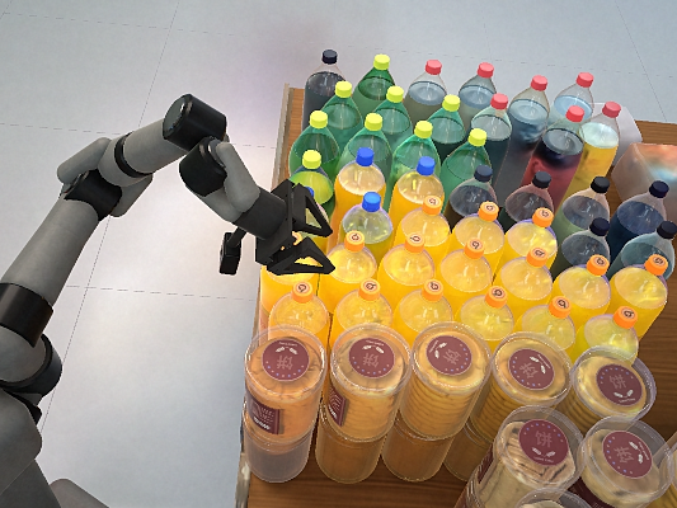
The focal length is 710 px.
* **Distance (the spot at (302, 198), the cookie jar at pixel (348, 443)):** 40 centimeters
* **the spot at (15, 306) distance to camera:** 95 centimeters
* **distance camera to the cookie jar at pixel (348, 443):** 108 centimeters
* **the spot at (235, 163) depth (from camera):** 84 centimeters
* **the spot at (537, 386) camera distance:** 99 centimeters
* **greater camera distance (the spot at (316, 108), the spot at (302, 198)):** The spot at (316, 108)
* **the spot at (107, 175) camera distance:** 103 centimeters
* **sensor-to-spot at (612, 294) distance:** 119 centimeters
